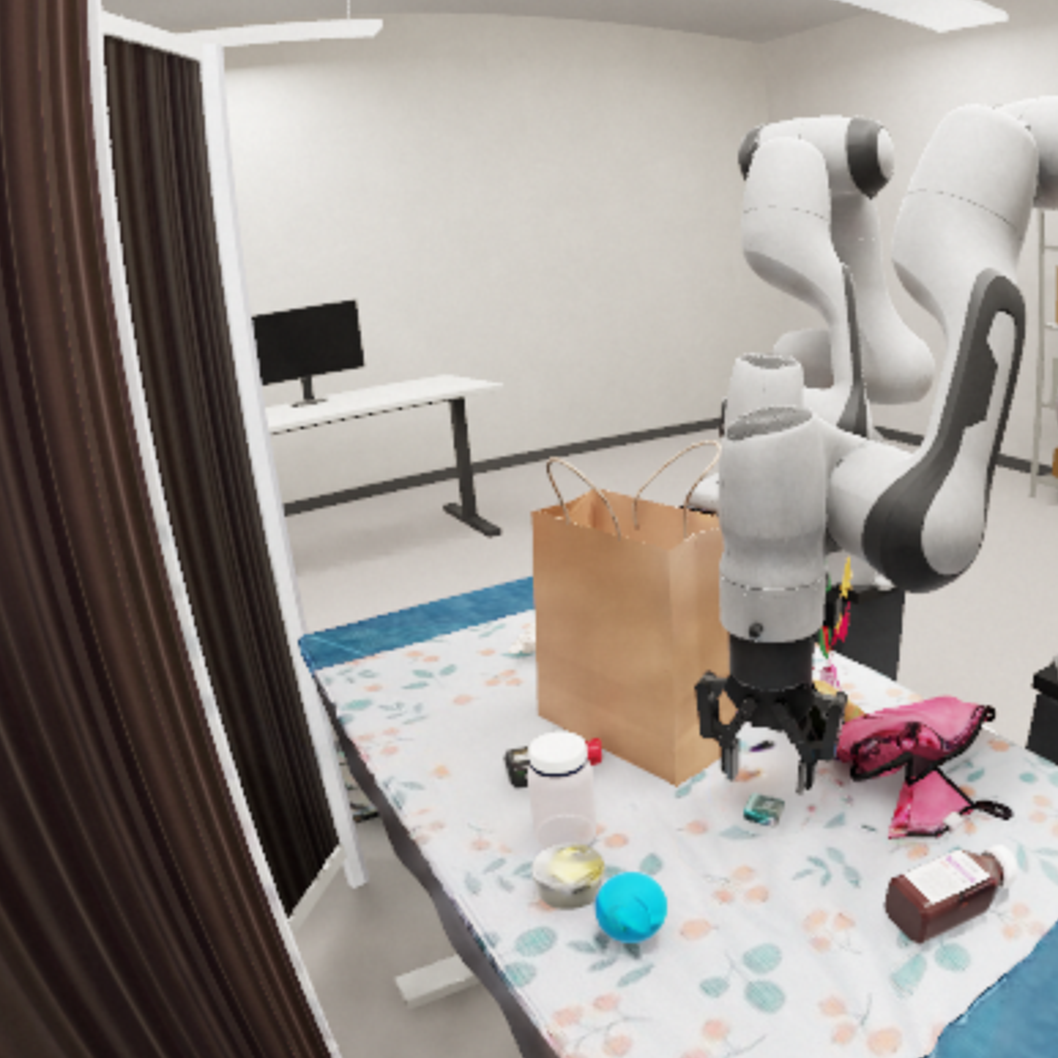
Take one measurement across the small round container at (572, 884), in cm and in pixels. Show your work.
Real size ≈ 6.0 cm
Opposite edges: (533, 876), (604, 876)
Size in pixels = 604 - 533 = 71 px
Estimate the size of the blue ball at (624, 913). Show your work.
Real size ≈ 5.4 cm
Opposite edges: (606, 932), (655, 883)
Size in pixels = √((655 - 606)² + (932 - 883)²) = 69 px
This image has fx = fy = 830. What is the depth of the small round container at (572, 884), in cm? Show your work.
Distance from the camera = focal length × real size / size in pixels = 830 × 6.0 / 71 = 70.1 cm
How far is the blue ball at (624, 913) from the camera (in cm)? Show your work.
Distance from the camera = focal length × real size / size in pixels = 830 × 5.4 / 69 = 65.0 cm
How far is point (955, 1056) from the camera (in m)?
0.480
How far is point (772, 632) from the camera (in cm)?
64.5
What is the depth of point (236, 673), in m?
1.382
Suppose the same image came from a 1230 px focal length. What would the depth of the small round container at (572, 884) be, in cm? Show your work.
Distance from the camera = focal length × real size / size in pixels = 1230 × 6.0 / 71 = 103.9 cm
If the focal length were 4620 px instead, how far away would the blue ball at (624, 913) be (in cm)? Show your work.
Distance from the camera = focal length × real size / size in pixels = 4620 × 5.4 / 69 = 361.6 cm
